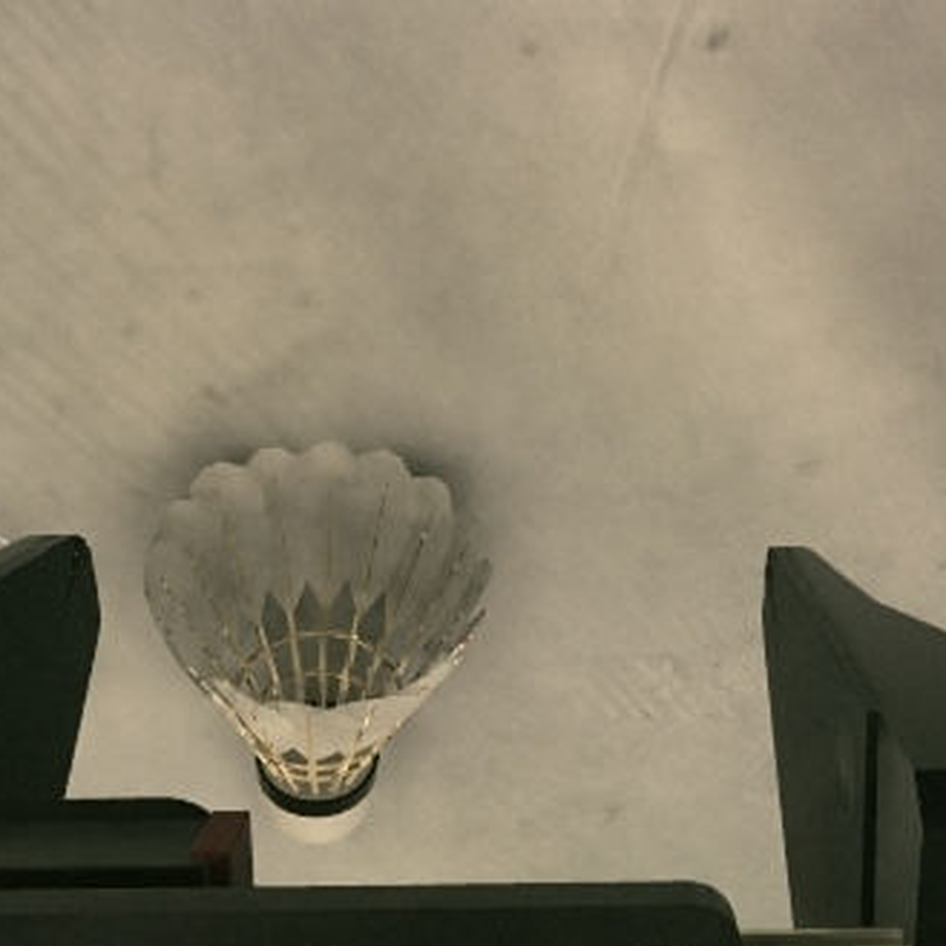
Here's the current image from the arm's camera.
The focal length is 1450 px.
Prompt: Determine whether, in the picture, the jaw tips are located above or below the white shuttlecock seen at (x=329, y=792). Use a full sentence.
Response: In the picture, the jaw tips are above the white shuttlecock seen at (x=329, y=792).

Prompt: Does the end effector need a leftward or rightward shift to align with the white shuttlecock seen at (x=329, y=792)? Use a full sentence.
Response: To grasp the white shuttlecock seen at (x=329, y=792), the jaws have to slide left.

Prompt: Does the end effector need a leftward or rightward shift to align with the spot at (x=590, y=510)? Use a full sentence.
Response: To grasp the spot at (x=590, y=510), the jaws have to slide right.

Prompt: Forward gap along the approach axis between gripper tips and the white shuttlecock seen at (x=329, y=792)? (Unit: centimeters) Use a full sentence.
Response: The along-axis distance from the fingertips to the white shuttlecock seen at (x=329, y=792) works out to 11.2 centimeters.

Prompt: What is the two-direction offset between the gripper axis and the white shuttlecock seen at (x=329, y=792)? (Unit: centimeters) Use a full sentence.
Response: The alignment correction needed for the white shuttlecock seen at (x=329, y=792) in gripper coordinates is 3.1 centimeters to the left and 6.3 centimeters down.

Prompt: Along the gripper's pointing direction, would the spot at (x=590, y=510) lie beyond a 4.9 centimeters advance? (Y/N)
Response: Y

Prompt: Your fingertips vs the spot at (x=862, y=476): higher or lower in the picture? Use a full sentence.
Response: In the picture, the fingertips appear lower than the spot at (x=862, y=476).

